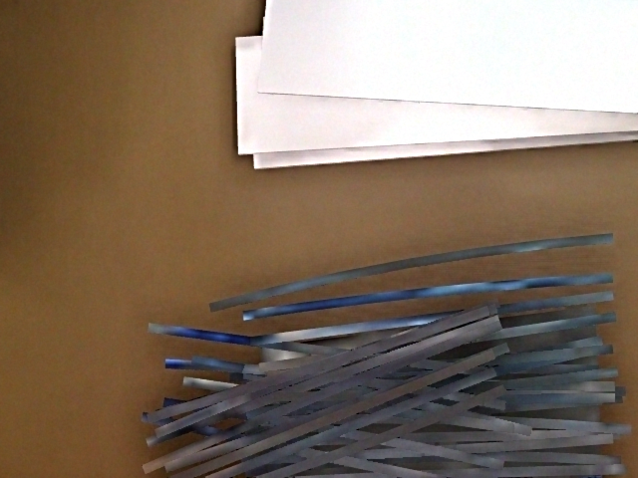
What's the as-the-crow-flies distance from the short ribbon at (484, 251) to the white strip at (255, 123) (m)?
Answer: 0.064 m
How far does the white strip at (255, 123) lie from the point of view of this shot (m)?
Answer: 0.264 m
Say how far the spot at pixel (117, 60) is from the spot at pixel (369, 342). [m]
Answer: 0.096 m
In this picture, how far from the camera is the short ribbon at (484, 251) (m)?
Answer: 0.252 m
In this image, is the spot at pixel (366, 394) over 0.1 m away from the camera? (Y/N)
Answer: Y
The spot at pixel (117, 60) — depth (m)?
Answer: 0.276 m
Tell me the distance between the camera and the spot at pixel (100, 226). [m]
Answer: 0.269 m
